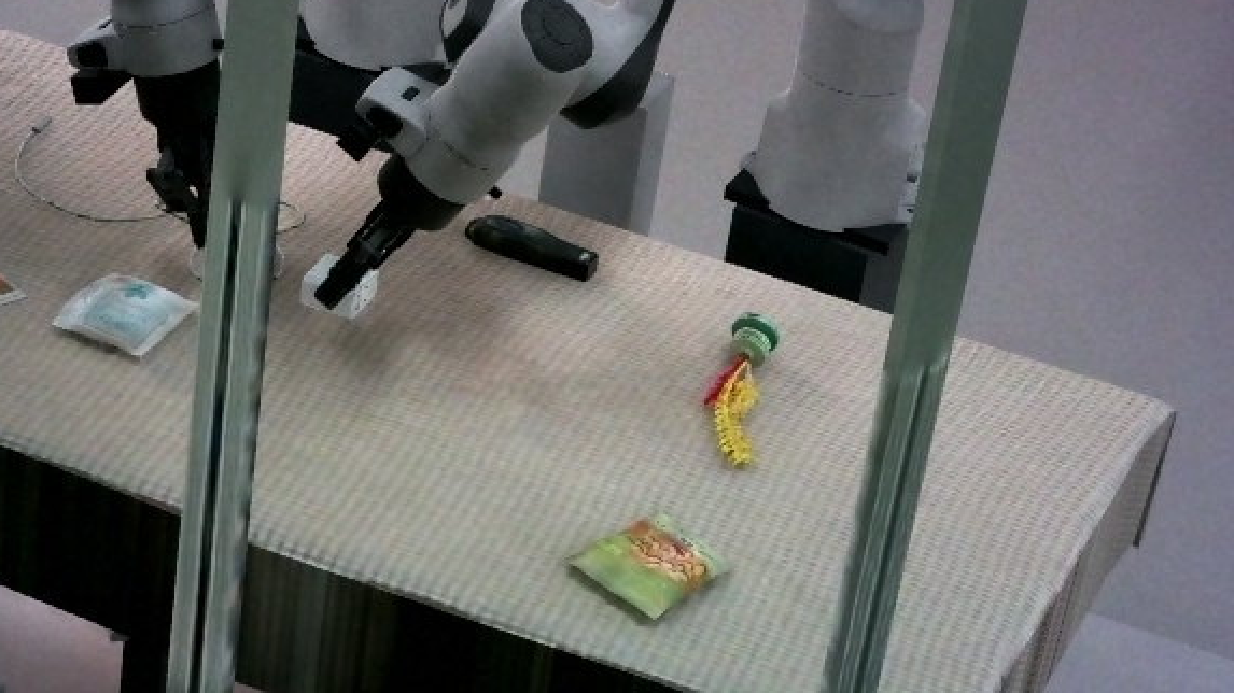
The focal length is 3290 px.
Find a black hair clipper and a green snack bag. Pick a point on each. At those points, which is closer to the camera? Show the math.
Black hair clipper: pixel (502, 229), depth ≈ 300.5 cm
Green snack bag: pixel (651, 554), depth ≈ 261.1 cm
Depths: 261.1 < 300.5
Closer: green snack bag
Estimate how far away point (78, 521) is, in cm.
267.7
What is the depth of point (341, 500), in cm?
266.0
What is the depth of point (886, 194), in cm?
312.1
